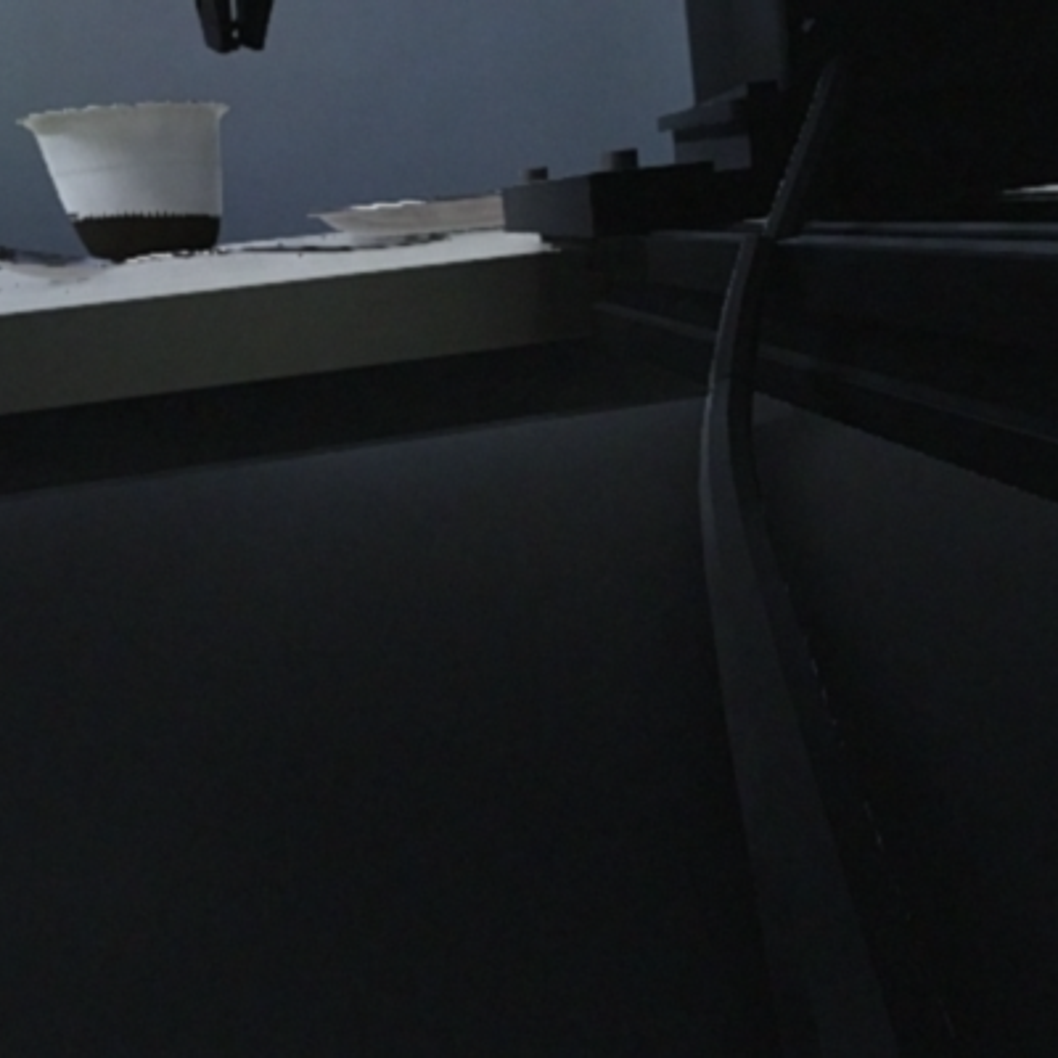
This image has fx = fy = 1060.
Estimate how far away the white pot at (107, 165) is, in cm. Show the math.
True size ≈ 6.0 cm
Edge pixels: (122, 103), (124, 211)
Apparent size = √((124 - 122)² + (211 - 103)²) = 108 px
Depth = focal length · true size / apparent size = 1060 · 6.0 / 108 = 58.9 cm
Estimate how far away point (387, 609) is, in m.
0.10
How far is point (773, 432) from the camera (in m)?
0.15
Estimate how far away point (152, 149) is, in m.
0.62
